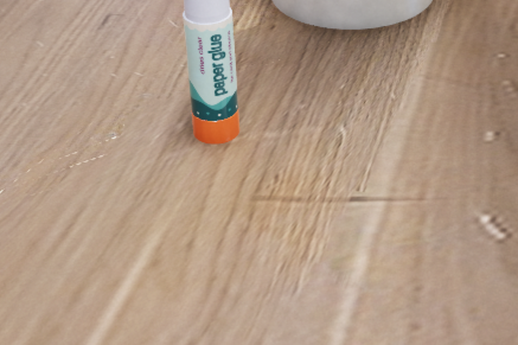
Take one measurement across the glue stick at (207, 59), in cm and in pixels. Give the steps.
True size ≈ 2.6 cm
Edges: (187, 61), (234, 57)
Size in pixels = sqrt((234 - 187)^2 + (61 - 57)^2) = 47 px
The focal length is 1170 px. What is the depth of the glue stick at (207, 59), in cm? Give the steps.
Depth = focal length * true size / size in pixels = 1170 * 2.6 / 47 = 64.7 cm
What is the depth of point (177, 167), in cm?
64.6
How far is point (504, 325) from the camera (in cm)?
52.8
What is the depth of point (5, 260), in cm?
58.4
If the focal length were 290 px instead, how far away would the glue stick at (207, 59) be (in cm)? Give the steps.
Depth = focal length * true size / size in pixels = 290 * 2.6 / 47 = 16.0 cm
